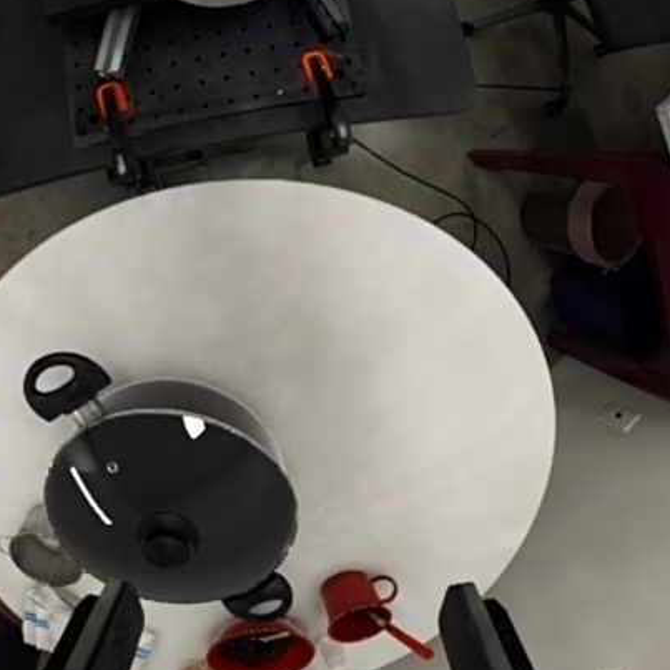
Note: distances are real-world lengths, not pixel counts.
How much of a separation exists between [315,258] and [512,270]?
1.14 metres

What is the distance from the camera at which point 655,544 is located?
0.74 metres

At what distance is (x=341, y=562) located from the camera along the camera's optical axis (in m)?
0.59

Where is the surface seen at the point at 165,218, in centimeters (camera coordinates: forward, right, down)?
(40.7, -16.8, -11.3)

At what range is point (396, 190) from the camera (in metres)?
1.23

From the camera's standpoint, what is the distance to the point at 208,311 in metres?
0.45

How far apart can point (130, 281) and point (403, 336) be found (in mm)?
305

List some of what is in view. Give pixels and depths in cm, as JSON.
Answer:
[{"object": "glass pot lid", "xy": [226, 514], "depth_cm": 37.1}, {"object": "black pot", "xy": [75, 399], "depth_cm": 33.1}]

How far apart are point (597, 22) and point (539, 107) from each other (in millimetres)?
498

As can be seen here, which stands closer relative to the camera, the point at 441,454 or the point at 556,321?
the point at 441,454

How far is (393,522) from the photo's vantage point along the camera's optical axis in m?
0.59

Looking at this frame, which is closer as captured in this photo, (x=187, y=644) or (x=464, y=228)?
(x=187, y=644)

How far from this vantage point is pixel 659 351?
1.17 metres

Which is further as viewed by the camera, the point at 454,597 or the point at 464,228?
the point at 464,228

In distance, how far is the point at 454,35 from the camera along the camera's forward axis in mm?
419

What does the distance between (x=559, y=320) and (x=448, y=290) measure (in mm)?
1235

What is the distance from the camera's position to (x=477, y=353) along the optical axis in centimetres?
54.5

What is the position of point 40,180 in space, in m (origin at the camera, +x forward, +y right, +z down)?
(0.363, -0.301, -0.149)
